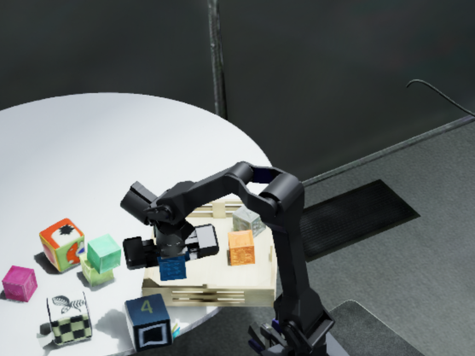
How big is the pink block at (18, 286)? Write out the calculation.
True span: about 7.4 cm
Endpoints: (16, 300), (22, 267)
Apparent span = sqrt((22 - 16)^2 + (300 - 267)^2) = 34 px
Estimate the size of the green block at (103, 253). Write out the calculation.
True span: about 7.6 cm
Endpoints: (97, 237), (110, 269)
Apparent span = sqrt((110 - 97)^2 + (269 - 237)^2) = 35 px
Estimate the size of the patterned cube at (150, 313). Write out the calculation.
True span: about 10.7 cm
Endpoints: (146, 296), (158, 347)
Apparent span = sqrt((158 - 146)^2 + (347 - 296)^2) = 52 px
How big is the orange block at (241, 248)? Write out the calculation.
True span: about 7.3 cm
Endpoints: (239, 231), (243, 264)
Apparent span = sqrt((243 - 239)^2 + (264 - 231)^2) = 33 px
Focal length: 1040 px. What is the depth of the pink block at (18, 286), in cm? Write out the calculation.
Distance from the camera = focal length * true span / apparent span = 1040 * 7.4 / 34 = 226.4 cm
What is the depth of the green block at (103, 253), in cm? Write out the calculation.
Distance from the camera = focal length * true span / apparent span = 1040 * 7.6 / 35 = 225.8 cm
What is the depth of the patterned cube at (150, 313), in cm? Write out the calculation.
Distance from the camera = focal length * true span / apparent span = 1040 * 10.7 / 52 = 214.0 cm
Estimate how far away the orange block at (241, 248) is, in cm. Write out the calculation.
Distance from the camera = focal length * true span / apparent span = 1040 * 7.3 / 33 = 230.1 cm
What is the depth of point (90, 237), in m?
2.42
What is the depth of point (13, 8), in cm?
279.2
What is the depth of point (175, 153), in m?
2.64
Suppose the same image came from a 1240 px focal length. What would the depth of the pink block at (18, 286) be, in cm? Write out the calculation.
Distance from the camera = focal length * true span / apparent span = 1240 * 7.4 / 34 = 269.9 cm
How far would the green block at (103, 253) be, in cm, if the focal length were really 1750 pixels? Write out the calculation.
Distance from the camera = focal length * true span / apparent span = 1750 * 7.6 / 35 = 380.0 cm
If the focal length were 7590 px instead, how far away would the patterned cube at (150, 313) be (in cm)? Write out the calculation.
Distance from the camera = focal length * true span / apparent span = 7590 * 10.7 / 52 = 1561.8 cm
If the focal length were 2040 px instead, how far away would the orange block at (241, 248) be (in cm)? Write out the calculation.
Distance from the camera = focal length * true span / apparent span = 2040 * 7.3 / 33 = 451.3 cm
